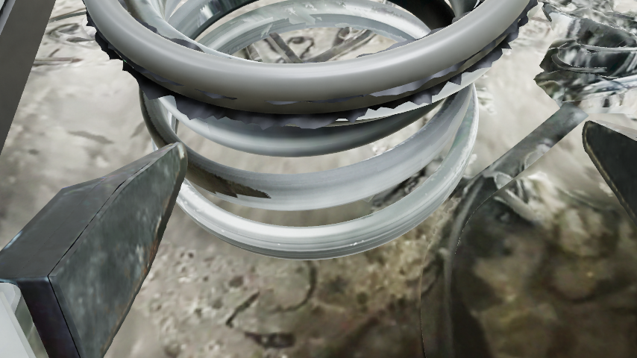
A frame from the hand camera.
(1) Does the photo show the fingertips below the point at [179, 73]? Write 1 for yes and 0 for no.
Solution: 1
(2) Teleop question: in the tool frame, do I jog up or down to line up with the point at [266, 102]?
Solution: down
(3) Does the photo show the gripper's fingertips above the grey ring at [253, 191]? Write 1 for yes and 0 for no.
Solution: 1
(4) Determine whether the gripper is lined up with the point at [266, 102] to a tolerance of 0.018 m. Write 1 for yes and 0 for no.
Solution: 0
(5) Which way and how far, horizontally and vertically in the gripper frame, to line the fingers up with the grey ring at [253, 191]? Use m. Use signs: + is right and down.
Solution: -0.064, 0.111
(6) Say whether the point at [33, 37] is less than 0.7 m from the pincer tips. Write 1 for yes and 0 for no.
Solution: 1
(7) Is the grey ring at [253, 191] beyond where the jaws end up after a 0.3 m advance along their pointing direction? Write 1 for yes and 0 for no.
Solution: 0
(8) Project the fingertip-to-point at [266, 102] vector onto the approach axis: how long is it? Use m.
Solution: 0.070
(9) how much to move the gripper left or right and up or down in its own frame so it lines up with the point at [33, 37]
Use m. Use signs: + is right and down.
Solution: -0.266, 0.046
